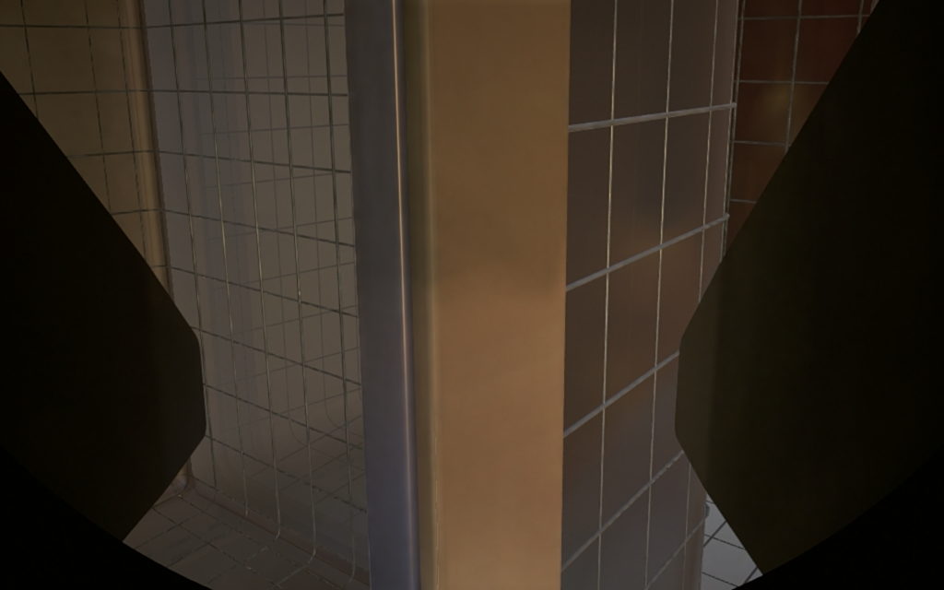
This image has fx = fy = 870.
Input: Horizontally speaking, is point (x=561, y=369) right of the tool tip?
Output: yes
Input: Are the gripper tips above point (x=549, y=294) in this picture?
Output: no
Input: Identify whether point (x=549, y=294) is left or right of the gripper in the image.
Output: right
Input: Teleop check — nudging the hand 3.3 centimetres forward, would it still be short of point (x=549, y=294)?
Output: yes
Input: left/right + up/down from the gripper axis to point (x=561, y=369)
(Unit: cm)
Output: right: 2.0 centimetres, then down: 1.7 centimetres
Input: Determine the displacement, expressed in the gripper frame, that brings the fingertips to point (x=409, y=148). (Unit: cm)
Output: left: 0.5 centimetres, then up: 2.4 centimetres, then forward: 3.0 centimetres
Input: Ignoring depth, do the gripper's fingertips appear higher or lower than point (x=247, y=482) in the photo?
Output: higher
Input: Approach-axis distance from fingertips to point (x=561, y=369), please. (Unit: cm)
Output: approximately 5.2 centimetres
